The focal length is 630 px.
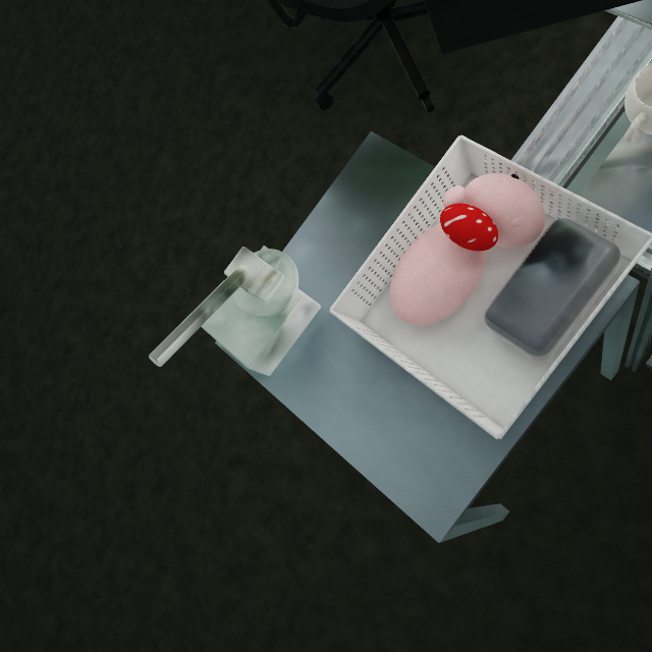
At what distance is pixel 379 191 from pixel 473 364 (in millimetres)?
356

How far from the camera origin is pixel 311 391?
1068 millimetres

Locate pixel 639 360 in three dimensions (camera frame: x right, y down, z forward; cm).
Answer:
(72.0, 7.8, 143.7)

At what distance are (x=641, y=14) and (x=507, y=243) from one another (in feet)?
1.213

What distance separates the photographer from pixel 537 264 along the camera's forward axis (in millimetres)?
890

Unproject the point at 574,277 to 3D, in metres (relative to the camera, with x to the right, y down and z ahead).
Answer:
(0.344, -0.067, 0.867)

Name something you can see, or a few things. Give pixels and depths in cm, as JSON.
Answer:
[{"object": "dark grey case", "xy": [571, 289], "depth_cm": 86.4}, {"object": "pink plush toy", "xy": [458, 242], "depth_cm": 90.7}]

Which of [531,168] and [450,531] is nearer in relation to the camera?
[450,531]

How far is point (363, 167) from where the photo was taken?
3.719ft

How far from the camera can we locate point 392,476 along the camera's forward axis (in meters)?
0.981

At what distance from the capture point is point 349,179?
113.8cm

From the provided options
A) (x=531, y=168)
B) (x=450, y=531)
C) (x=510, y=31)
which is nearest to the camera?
(x=510, y=31)

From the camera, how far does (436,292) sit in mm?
950

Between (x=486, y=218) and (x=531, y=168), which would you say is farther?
(x=531, y=168)

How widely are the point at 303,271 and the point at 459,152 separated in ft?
1.112

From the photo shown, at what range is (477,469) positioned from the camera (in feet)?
3.068

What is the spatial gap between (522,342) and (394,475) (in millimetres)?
287

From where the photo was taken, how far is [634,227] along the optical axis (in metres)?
0.842
